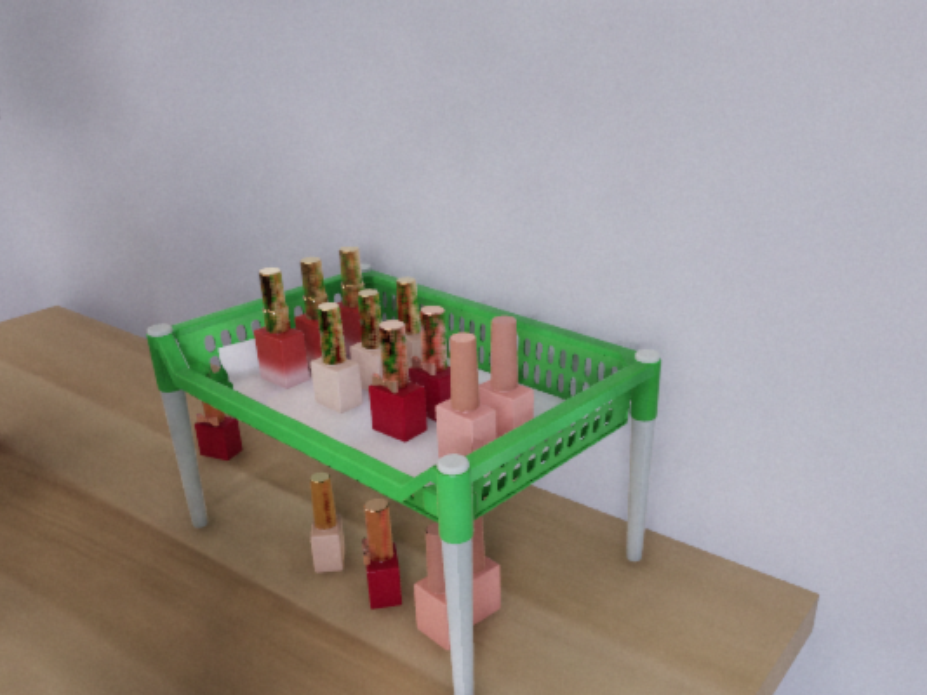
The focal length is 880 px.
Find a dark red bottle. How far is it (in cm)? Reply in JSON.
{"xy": [409, 407], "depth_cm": 56.1}
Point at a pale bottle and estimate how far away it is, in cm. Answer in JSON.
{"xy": [338, 390], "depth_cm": 59.5}
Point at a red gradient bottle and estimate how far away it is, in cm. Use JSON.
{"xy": [279, 353], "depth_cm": 62.5}
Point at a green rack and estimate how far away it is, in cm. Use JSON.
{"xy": [456, 530], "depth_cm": 46.5}
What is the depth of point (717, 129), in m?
0.539
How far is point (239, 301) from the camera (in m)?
0.897
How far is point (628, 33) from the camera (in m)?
0.548
